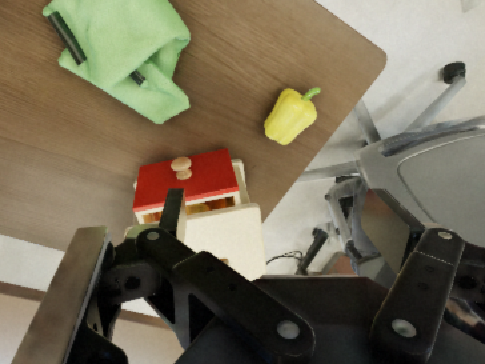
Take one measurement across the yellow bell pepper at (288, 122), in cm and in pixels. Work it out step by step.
Real size ≈ 6.3 cm
Opposite edges: (277, 142), (305, 93)
Size in pixels = √((305 - 277)² + (142 - 93)²) = 56 px
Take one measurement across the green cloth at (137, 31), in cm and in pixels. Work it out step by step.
Real size ≈ 11.5 cm
Opposite edges: (82, 77), (170, 4)
Size in pixels = √((170 - 82)² + (77 - 4)²) = 114 px
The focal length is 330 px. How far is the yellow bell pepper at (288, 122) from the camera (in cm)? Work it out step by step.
Depth = focal length × real size / size in pixels = 330 × 6.3 / 56 = 37.1 cm
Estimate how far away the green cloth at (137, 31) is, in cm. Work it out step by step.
Depth = focal length × real size / size in pixels = 330 × 11.5 / 114 = 33.3 cm
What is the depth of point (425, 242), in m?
0.111
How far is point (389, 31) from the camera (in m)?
1.061
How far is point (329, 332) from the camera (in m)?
0.081
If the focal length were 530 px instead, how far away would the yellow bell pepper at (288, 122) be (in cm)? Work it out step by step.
Depth = focal length × real size / size in pixels = 530 × 6.3 / 56 = 59.6 cm
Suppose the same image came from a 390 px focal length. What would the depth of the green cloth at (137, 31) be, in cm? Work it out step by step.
Depth = focal length × real size / size in pixels = 390 × 11.5 / 114 = 39.3 cm
